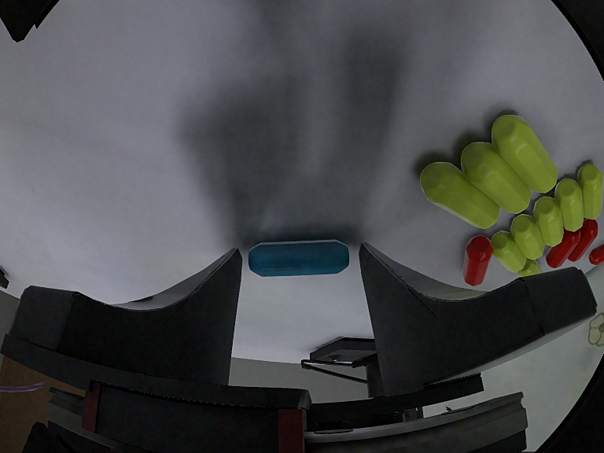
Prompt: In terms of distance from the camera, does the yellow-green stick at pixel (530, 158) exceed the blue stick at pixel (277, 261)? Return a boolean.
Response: False

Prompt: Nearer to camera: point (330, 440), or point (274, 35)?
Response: point (330, 440)

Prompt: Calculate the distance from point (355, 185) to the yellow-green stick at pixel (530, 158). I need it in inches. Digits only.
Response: 2.9

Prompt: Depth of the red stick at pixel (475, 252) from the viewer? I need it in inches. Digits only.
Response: 5.6

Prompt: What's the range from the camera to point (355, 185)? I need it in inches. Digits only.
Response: 4.6

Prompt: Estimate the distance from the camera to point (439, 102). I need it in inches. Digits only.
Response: 3.3

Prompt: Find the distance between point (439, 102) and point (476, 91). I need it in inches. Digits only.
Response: 0.6

